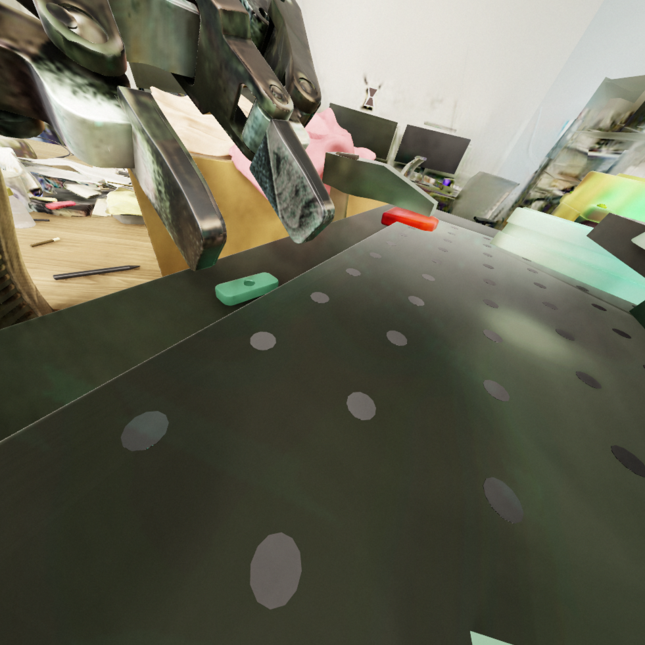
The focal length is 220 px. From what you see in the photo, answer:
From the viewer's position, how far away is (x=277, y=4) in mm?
84

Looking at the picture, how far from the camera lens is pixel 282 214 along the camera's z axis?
0.086 m

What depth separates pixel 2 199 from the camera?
0.814ft

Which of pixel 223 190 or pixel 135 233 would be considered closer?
pixel 223 190

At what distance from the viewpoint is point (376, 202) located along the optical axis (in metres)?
0.466

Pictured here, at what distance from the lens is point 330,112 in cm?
36.4

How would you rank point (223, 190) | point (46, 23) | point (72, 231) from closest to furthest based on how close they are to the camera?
point (46, 23) → point (223, 190) → point (72, 231)

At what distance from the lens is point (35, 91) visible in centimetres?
4.4

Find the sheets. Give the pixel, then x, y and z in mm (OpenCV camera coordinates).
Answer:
[82,177], at (-797, -481, 700)

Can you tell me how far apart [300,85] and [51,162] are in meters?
1.192

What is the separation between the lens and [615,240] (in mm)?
101

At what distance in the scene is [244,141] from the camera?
8.2 cm

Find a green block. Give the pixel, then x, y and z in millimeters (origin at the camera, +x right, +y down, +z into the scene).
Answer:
[248,291], at (-27, -11, 78)

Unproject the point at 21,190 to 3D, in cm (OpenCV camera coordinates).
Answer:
(-78.5, -34.5, 54.8)

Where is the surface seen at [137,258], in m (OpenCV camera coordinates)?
(-0.459, -0.159, 0.525)

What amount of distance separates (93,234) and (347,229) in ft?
2.497

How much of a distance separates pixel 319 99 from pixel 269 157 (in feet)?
0.113

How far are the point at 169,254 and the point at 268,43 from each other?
0.334m

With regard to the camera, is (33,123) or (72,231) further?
(72,231)
